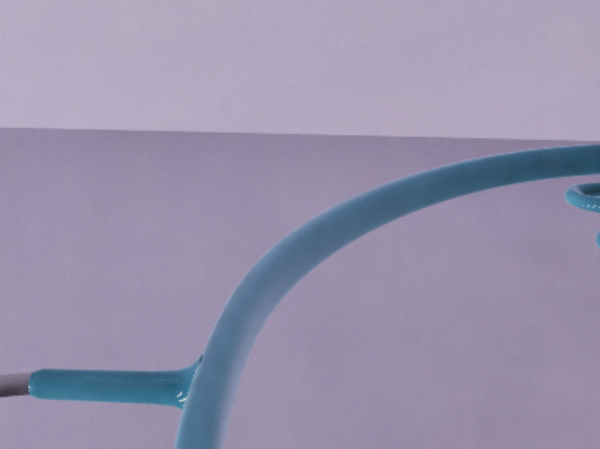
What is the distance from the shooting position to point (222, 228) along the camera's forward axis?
0.510 m

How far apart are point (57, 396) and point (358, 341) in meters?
0.350

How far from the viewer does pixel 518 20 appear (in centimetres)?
41.4

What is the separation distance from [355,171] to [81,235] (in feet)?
0.484

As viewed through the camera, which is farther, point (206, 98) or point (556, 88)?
point (206, 98)

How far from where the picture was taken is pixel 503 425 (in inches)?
18.03

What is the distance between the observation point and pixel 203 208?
51.6 cm

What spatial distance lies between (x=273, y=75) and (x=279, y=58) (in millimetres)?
15

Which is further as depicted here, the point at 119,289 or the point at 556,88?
the point at 119,289

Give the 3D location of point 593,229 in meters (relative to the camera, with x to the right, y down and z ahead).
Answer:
(0.145, 0.003, 0.489)

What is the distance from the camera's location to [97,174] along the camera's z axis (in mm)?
530

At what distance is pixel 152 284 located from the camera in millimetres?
503

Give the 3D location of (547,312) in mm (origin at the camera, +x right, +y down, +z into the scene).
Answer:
(119, 43, 476)

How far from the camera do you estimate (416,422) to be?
1.518 ft

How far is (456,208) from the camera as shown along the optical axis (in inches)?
19.72

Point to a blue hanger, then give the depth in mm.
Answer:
(380, 205), 249 mm

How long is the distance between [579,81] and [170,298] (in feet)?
0.735
